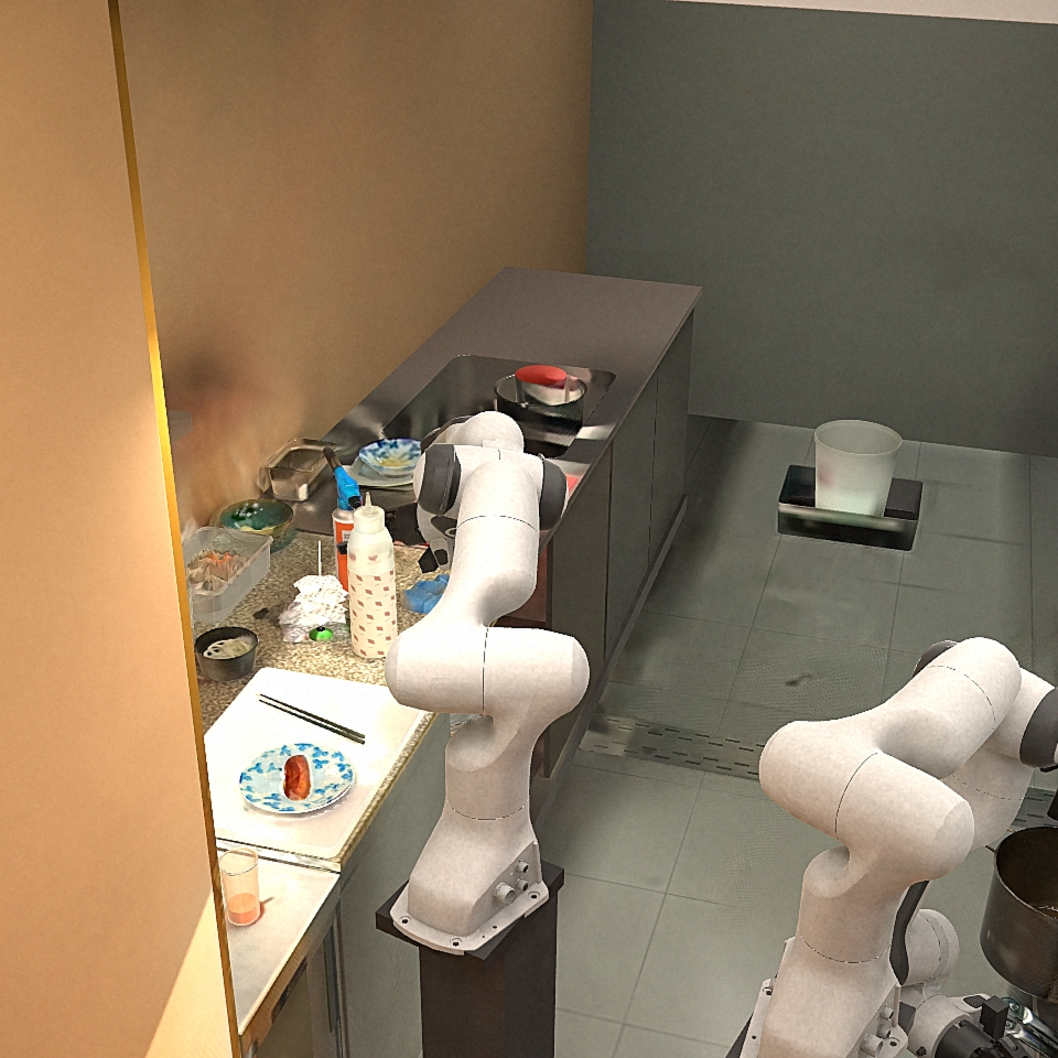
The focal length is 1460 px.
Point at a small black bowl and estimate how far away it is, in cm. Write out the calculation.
Position in the image: (233, 668)
Endpoints: (196, 653), (256, 653)
Apparent size = 256 − 196 = 60 px
Real size ≈ 10.2 cm
Depth = focal length × real size ÷ apparent size = 1460 × 10.2 ÷ 60 = 248.2 cm
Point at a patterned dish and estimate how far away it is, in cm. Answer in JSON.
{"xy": [387, 460], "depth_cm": 315.9}
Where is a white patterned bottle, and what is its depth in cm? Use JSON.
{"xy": [370, 632], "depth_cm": 244.3}
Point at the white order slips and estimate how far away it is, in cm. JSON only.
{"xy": [315, 598], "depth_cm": 247.6}
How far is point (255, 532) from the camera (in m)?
2.780
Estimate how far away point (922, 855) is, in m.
1.538
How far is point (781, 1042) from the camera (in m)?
1.671
